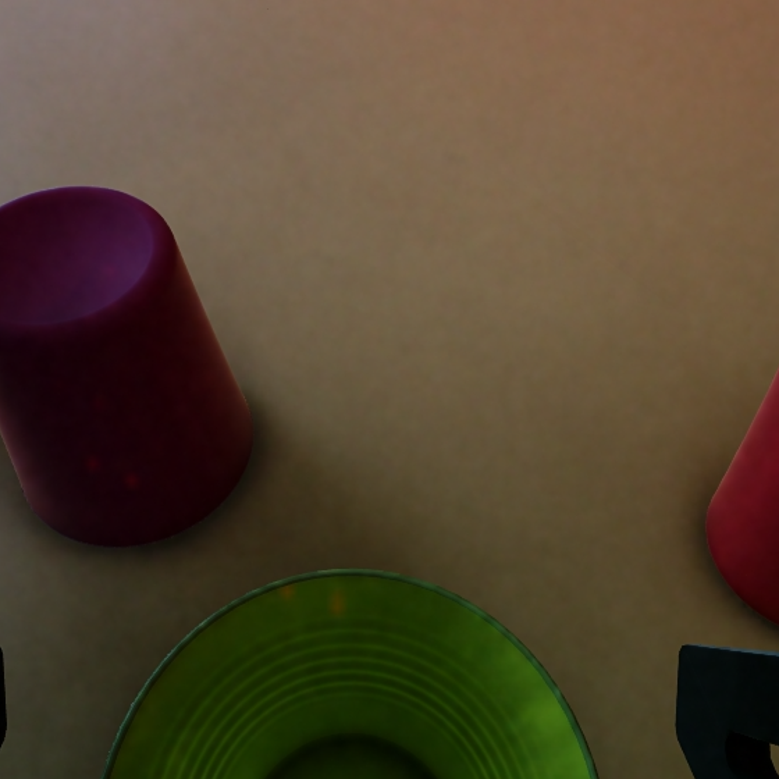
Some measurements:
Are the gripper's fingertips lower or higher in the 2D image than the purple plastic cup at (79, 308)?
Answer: Lower
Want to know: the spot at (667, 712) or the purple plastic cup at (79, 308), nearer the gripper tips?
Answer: The purple plastic cup at (79, 308)
